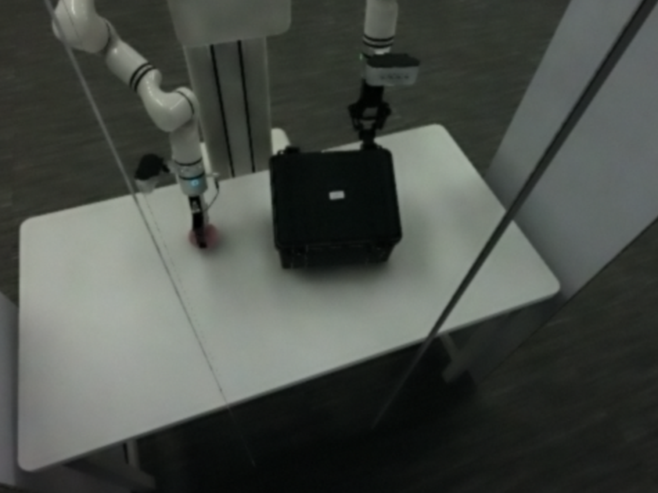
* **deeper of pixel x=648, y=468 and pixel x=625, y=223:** pixel x=648, y=468
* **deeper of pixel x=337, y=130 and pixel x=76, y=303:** pixel x=337, y=130
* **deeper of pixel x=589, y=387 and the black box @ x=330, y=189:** pixel x=589, y=387
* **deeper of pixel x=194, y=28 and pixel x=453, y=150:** pixel x=453, y=150
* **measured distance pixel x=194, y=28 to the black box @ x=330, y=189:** 0.463 meters
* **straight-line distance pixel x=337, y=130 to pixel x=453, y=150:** 1.199 meters
